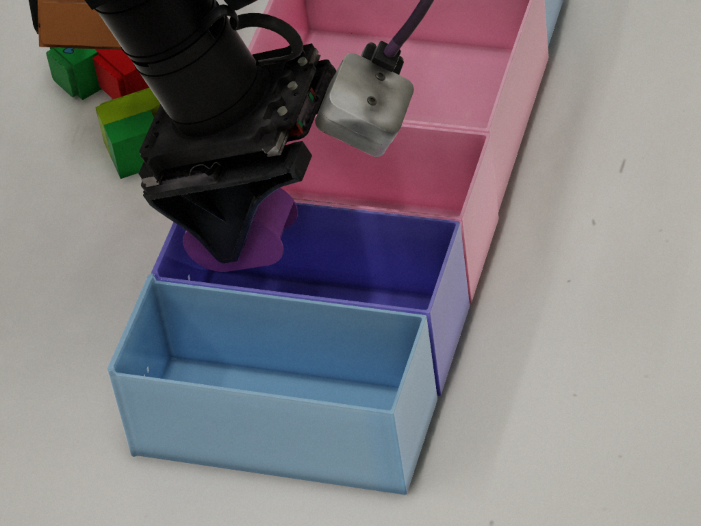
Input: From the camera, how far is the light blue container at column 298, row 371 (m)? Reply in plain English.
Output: The light blue container at column 298, row 371 sits 1.54 m from the camera.
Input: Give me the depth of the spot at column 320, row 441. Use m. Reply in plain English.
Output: Looking through the camera, the spot at column 320, row 441 is about 1.47 m away.
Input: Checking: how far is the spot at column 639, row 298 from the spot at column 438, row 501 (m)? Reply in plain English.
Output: The Euclidean distance from the spot at column 639, row 298 to the spot at column 438, row 501 measures 0.19 m.
